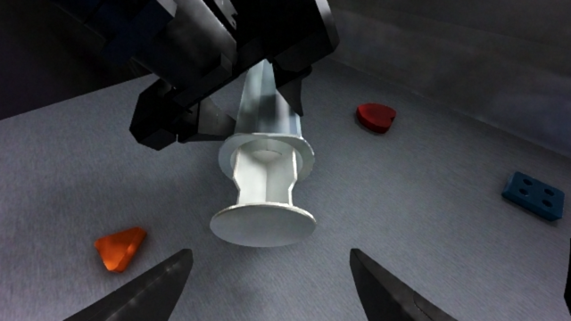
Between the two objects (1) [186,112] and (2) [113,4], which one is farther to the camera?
(1) [186,112]

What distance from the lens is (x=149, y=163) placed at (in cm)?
27.1

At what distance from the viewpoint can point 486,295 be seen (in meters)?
0.173

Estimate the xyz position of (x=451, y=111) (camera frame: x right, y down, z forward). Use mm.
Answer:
(294, -87, 345)

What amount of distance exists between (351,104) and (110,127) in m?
0.411

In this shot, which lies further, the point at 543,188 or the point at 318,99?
the point at 318,99

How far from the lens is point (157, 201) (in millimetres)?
233

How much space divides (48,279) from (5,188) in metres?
0.164

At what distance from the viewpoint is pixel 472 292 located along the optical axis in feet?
0.575

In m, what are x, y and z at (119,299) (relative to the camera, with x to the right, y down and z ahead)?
(-0.058, 0.049, 0.069)

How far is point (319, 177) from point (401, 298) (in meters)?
0.187

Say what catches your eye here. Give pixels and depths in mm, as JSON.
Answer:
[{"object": "red heart-shaped block", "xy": [373, 119], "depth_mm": 310}, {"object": "syringe", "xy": [256, 144], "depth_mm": 177}, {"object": "orange block", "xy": [119, 252], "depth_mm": 184}, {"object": "blue block", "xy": [531, 187], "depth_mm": 232}]

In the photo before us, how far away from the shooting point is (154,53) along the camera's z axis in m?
0.111

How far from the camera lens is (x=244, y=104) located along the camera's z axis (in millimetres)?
195

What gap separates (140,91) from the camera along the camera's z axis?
389mm

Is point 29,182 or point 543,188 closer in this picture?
point 543,188

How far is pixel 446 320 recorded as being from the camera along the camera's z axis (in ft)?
0.198

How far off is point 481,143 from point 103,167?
0.545 metres
